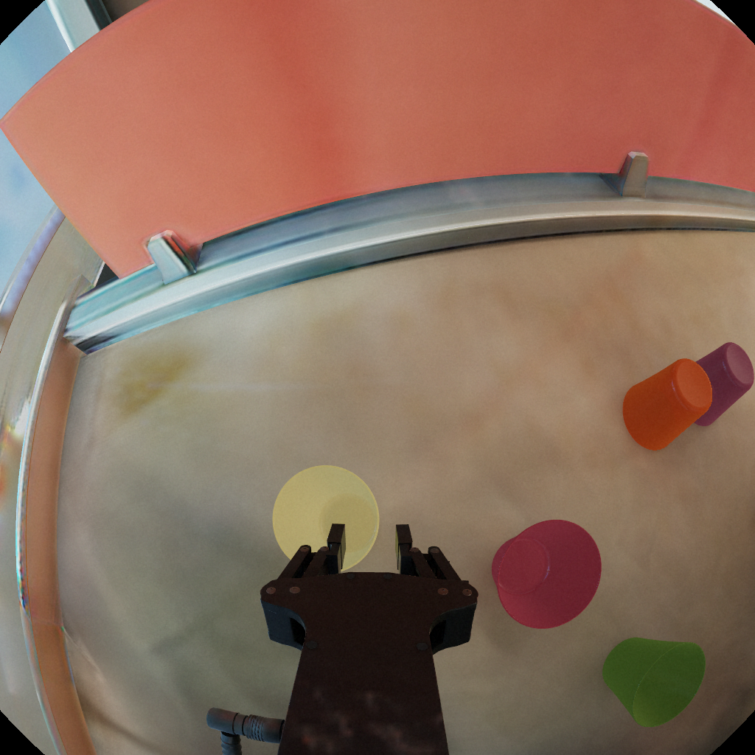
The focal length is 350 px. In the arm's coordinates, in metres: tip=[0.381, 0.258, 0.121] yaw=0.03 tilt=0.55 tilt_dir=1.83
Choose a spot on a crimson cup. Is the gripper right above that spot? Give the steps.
Crimson cup: pixel (542, 558)
Going straight down, the gripper lands at: (389, 537)
Gap right in the picture ≈ 0.135 m
Gap up in the picture ≈ -0.029 m
Picture right, in the arm's axes = (cos(yaw), sin(yaw)) = (cos(0.03), sin(0.03)) = (1.000, 0.030)
Picture up, in the arm's axes = (-sin(yaw), cos(yaw)) = (-0.030, 1.000)
Move = gap right × picture right + gap up × picture up = 0.135 × (1.000, 0.030) + (-0.029) × (-0.030, 1.000) = (0.136, -0.025) m
Goal = tip + move = (0.381, 0.258) + (0.136, -0.025) = (0.517, 0.233) m
Distance to move = √(0.136² + (-0.025)²) = 0.138 m
Lined up (within 0.02 m)? 0.138 ≥ 0.02, so no
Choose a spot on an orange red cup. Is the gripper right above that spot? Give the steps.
Orange red cup: pixel (651, 410)
Going straight down, the gripper lands at: (389, 537)
Gap right in the picture ≈ 0.250 m
Gap up in the picture ≈ 0.086 m
Picture right, in the arm's axes = (cos(yaw), sin(yaw)) = (cos(0.03), sin(0.03)) = (1.000, 0.030)
Picture up, in the arm's axes = (-sin(yaw), cos(yaw)) = (-0.030, 1.000)
Move = gap right × picture right + gap up × picture up = 0.250 × (1.000, 0.030) + 0.086 × (-0.030, 1.000) = (0.247, 0.093) m
Goal = tip + move = (0.381, 0.258) + (0.247, 0.093) = (0.628, 0.351) m
Distance to move = √(0.247² + 0.093²) = 0.264 m
Lined up (within 0.02 m)? 0.264 ≥ 0.02, so no
